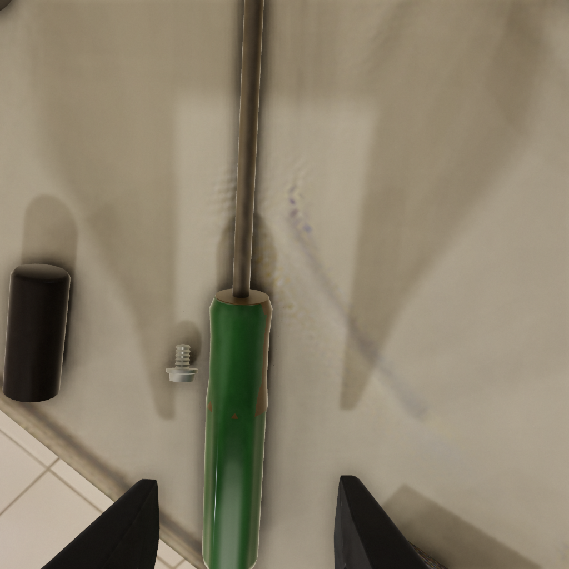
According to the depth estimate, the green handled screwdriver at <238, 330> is 4.0 inches from the camera.
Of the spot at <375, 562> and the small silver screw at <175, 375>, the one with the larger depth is the small silver screw at <175, 375>.
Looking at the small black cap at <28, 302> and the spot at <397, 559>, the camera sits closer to the spot at <397, 559>.
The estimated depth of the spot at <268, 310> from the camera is 4.1 inches.
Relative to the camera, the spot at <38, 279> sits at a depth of 4.0 inches.
